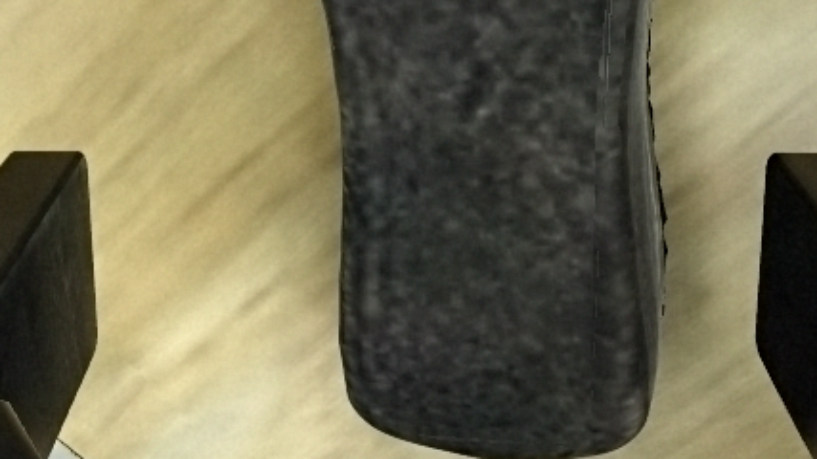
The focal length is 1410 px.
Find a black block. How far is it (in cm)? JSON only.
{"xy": [504, 148], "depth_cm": 20.4}
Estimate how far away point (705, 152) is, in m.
0.231
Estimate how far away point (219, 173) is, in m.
0.253
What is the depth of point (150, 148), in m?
0.253
